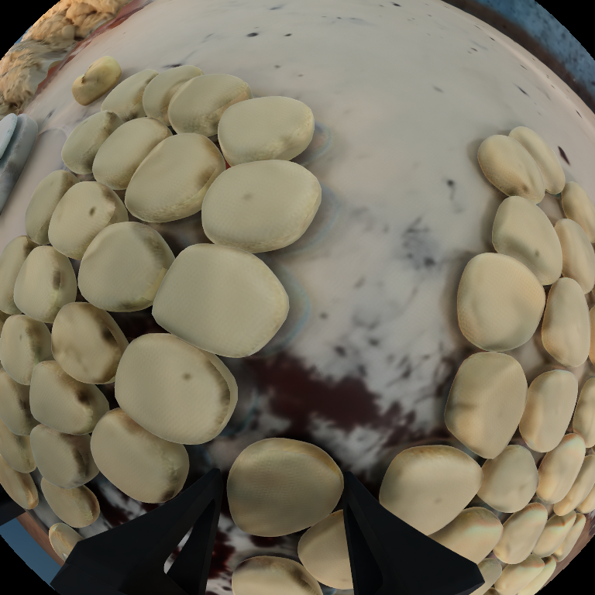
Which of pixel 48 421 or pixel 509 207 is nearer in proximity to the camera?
pixel 48 421

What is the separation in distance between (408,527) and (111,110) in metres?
0.264

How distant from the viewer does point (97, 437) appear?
84mm

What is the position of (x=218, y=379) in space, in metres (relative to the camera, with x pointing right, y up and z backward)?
(-0.030, -0.031, -0.094)

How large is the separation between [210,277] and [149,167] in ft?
0.226

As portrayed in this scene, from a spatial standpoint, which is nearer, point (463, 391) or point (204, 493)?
point (204, 493)

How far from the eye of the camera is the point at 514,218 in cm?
10.4

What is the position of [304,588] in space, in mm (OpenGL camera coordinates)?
(4, -156, -78)

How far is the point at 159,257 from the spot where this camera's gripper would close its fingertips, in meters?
0.112

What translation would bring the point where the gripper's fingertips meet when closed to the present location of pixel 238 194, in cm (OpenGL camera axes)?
(-1.7, 12.6, -0.1)

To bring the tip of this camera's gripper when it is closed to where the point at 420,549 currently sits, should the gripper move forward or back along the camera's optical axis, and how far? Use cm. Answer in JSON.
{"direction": "back", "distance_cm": 5.9}

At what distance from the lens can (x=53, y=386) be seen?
0.086 metres

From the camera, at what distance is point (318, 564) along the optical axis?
0.079 metres

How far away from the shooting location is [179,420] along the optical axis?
8.7cm

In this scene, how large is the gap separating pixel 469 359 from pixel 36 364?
23.0 cm

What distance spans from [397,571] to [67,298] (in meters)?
0.178

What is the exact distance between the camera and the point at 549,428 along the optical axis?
8.7 cm

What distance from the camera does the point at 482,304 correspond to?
0.098m

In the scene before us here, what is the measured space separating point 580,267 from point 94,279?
0.928 ft

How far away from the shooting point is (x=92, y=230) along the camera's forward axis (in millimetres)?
99

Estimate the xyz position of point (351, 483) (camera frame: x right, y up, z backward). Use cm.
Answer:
(2.1, -7.4, -8.4)

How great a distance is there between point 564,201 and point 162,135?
290 mm

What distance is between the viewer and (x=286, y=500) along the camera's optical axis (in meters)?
0.084

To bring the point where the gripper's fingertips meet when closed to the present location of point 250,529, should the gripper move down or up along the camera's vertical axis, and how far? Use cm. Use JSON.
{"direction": "down", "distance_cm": 1.9}
